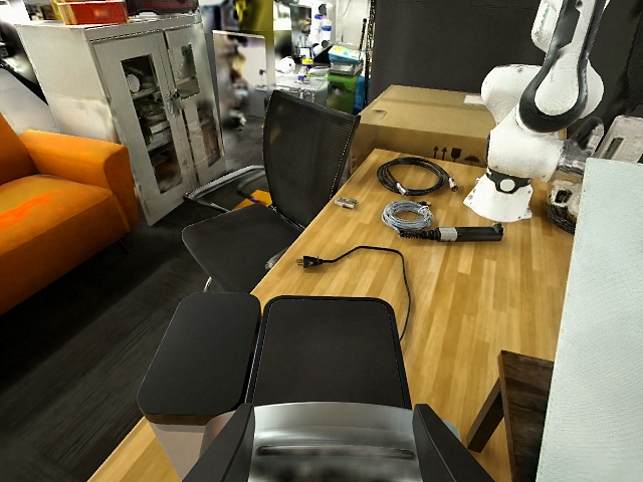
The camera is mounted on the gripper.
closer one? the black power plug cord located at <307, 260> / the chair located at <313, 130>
The black power plug cord
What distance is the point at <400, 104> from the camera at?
63.0 inches
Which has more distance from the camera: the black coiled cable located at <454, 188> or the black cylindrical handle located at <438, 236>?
The black coiled cable
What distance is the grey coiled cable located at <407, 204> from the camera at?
41.1 inches
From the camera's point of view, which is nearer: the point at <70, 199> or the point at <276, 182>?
The point at <276, 182>
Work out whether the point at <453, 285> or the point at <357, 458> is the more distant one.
The point at <453, 285>
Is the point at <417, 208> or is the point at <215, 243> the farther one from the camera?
The point at <215, 243>
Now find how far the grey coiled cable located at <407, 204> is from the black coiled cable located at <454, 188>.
8.7 inches
